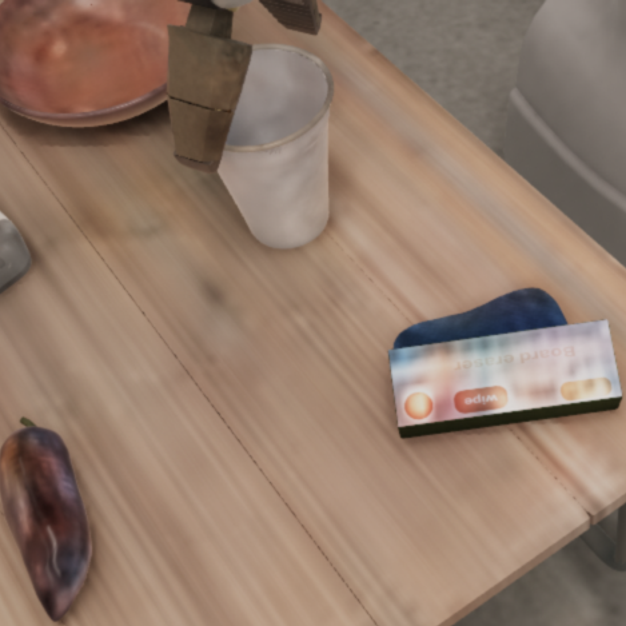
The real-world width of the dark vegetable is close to 5 cm.
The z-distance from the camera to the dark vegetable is 77 cm.
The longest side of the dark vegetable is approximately 12 cm.
